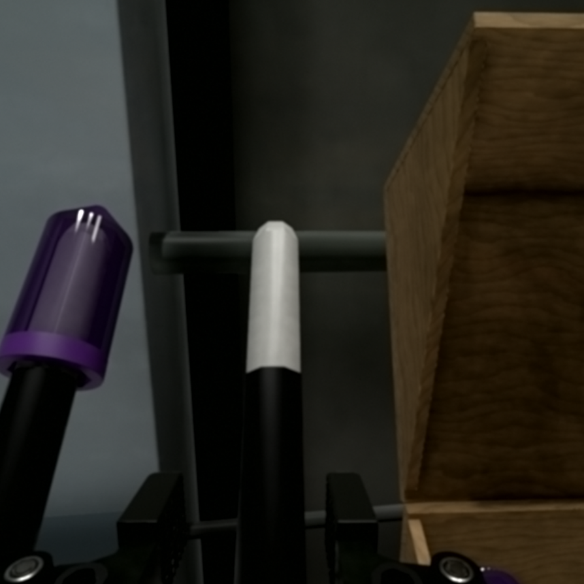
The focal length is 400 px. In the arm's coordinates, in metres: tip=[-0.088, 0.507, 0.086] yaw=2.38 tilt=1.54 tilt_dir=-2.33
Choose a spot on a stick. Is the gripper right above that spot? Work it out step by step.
Stick: pixel (272, 374)
Spot straight below the gripper: (254, 534)
Offset right in the image ≈ 0.003 m
Offset up in the image ≈ 0.025 m
Image right, in the arm's axes = (cos(yaw), sin(yaw)) = (cos(2.38), sin(2.38)) = (-0.724, 0.690)
Image up, in the arm's axes = (-sin(yaw), cos(yaw)) = (-0.690, -0.724)
Move = offset right × image right + offset up × image up = 0.003 × (-0.724, 0.690) + 0.025 × (-0.690, -0.724) = (-0.019, -0.016) m
New position = tip + move = (-0.088, 0.507) + (-0.019, -0.016) = (-0.107, 0.491) m
Length of the move = √((-0.019)² + (-0.016)²) = 0.025 m
Lined up (within 0.02 m)? 0.025 ≥ 0.02, so no
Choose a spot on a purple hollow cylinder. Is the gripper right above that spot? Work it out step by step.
Purple hollow cylinder: pixel (61, 331)
Spot straight below the gripper: (254, 534)
Offset right in the image ≈ -0.056 m
Offset up in the image ≈ 0.032 m
Image right, in the arm's axes = (cos(yaw), sin(yaw)) = (cos(2.38), sin(2.38)) = (-0.724, 0.690)
Image up, in the arm's axes = (-sin(yaw), cos(yaw)) = (-0.690, -0.724)
Move = offset right × image right + offset up × image up = -0.056 × (-0.724, 0.690) + 0.032 × (-0.690, -0.724) = (0.018, -0.062) m
New position = tip + move = (-0.088, 0.507) + (0.018, -0.062) = (-0.070, 0.445) m
Length of the move = √(0.018² + (-0.062)²) = 0.065 m
Lined up (within 0.02 m)? 0.065 ≥ 0.02, so no
